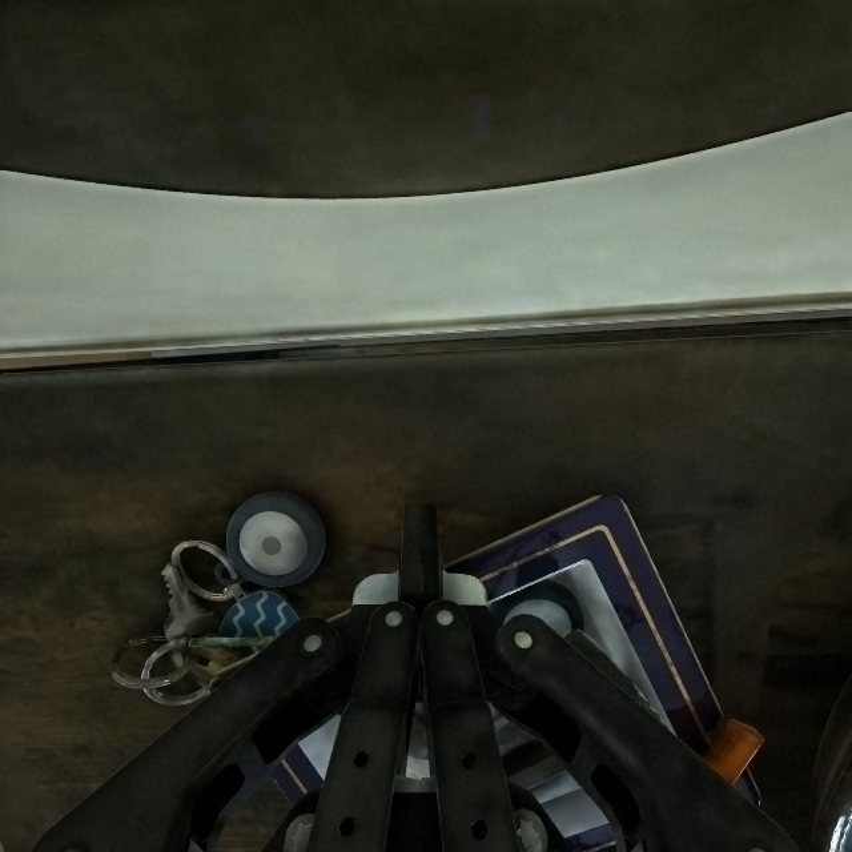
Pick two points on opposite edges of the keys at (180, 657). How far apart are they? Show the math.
Physical size ≈ 4.3 cm
Opposite edges: (151, 698), (214, 611)
Apparent size = √((214 − 151)² + (698 − 611)²) = 107 px
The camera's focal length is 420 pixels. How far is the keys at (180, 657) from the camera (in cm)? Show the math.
Depth = focal length × physical size / apparent size = 420 × 4.3 / 107 = 16.9 cm
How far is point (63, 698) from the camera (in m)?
0.191
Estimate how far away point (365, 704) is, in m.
0.083
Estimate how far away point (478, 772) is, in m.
0.072
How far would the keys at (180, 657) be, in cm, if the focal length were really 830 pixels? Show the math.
Depth = focal length × physical size / apparent size = 830 × 4.3 / 107 = 33.4 cm
